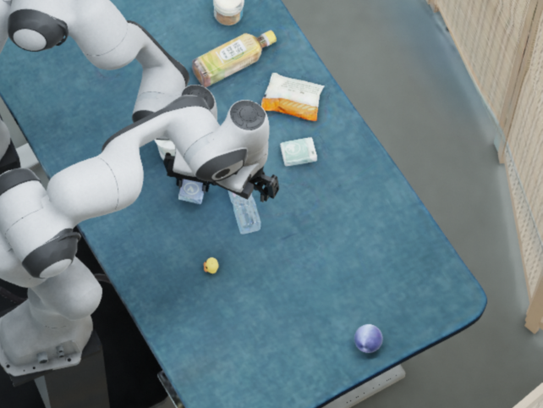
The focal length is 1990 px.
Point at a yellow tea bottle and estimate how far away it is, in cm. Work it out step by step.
Location: (238, 59)
Opposite edges: (195, 75), (268, 38)
Apparent span = sqrt((268 - 195)**2 + (75 - 38)**2) = 82 px
Physical span ~ 19.1 cm
Depth = focal length * physical span / apparent span = 1990 * 19.1 / 82 = 463.5 cm
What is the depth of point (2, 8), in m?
4.00
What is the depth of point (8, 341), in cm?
429.0
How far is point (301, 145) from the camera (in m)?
4.54
